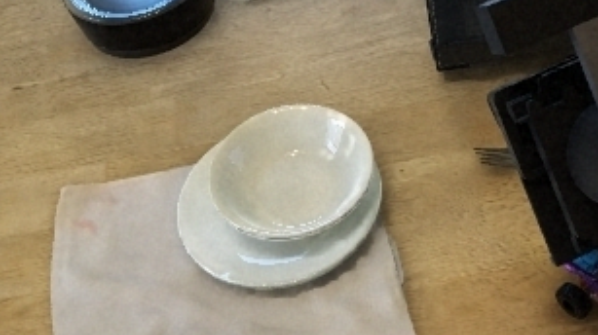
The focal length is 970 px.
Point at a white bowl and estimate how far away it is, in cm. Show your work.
Pixel: (322, 180)
Endpoints: (208, 171), (371, 171)
Size in pixels = 371 - 208 = 163 px
Physical size ≈ 13.6 cm
Distance = focal length · physical size / size in pixels = 970 · 13.6 / 163 = 80.9 cm
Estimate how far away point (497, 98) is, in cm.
50.3
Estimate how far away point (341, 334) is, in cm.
72.9
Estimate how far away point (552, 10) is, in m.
0.456
